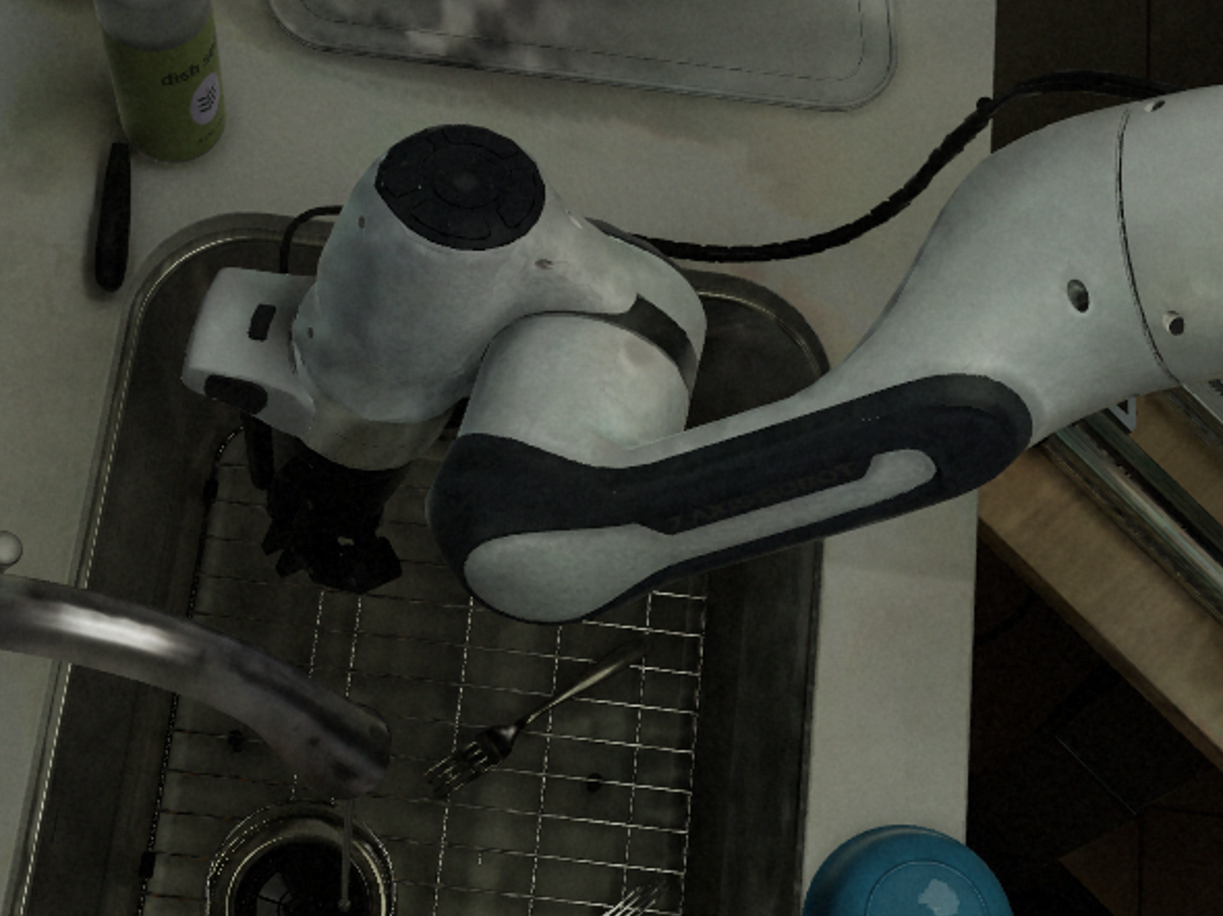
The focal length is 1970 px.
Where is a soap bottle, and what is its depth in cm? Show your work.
Location: (171, 36)
Edge pixels: (106, 51), (217, 35)
Apparent size = √((217 - 106)² + (51 - 35)²) = 112 px
True size ≈ 6.2 cm
Distance from the camera = focal length · true size / apparent size = 1970 · 6.2 / 112 = 109.1 cm
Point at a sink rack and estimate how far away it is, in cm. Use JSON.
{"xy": [595, 778], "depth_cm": 130.2}
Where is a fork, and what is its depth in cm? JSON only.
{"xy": [498, 751], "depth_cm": 129.8}
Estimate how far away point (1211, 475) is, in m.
1.380
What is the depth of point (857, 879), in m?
1.034
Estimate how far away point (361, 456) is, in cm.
93.5
